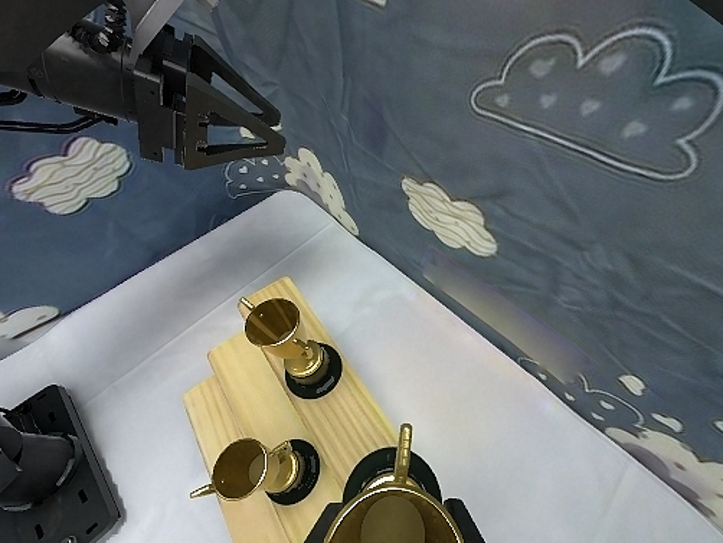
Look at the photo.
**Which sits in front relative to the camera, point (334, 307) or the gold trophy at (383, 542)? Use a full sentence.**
Between point (334, 307) and the gold trophy at (383, 542), the one that comes first in depth is the gold trophy at (383, 542).

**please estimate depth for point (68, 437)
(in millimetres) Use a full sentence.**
Relative to the camera, point (68, 437) sits at a depth of 373 mm.

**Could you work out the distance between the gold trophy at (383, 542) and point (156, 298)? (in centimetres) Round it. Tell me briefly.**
Straight-line distance, the gold trophy at (383, 542) to point (156, 298): 53 cm.

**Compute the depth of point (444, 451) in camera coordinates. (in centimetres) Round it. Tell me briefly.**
From the lens, point (444, 451) is about 33 cm away.

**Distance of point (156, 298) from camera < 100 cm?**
yes

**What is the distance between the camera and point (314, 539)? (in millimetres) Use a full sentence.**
From the viewpoint of this photo, point (314, 539) is 69 mm away.

